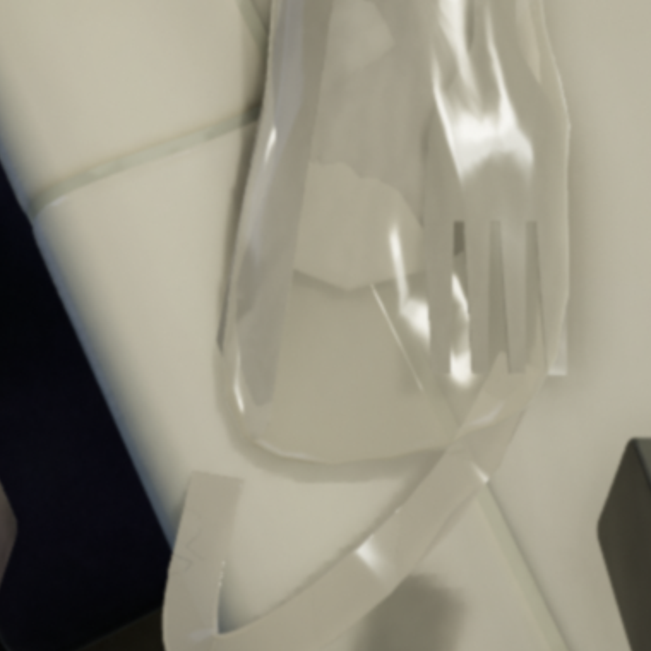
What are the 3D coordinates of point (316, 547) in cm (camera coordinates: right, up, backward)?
(-0.2, -3.8, -14.0)

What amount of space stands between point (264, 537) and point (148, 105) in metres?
0.081

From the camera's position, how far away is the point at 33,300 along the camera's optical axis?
47.3cm

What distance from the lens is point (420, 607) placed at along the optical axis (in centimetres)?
14.1

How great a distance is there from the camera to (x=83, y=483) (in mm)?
461

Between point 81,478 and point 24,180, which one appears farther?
point 81,478

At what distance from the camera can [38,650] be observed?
45.1 centimetres

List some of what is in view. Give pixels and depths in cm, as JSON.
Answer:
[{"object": "clear packaged utensils", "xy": [386, 194], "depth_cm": 13.6}]

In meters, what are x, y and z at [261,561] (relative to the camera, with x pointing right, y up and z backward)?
(-0.011, -0.040, -0.138)

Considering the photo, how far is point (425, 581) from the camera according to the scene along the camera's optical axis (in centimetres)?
14.2

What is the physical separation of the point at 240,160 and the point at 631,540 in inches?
3.68

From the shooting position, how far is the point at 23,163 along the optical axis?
0.485 ft

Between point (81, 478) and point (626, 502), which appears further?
point (81, 478)

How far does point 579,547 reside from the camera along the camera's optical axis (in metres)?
0.144

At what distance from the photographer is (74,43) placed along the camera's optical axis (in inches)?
5.92

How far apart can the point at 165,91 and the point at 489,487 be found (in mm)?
93

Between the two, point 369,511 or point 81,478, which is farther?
point 81,478

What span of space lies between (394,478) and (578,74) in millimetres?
83
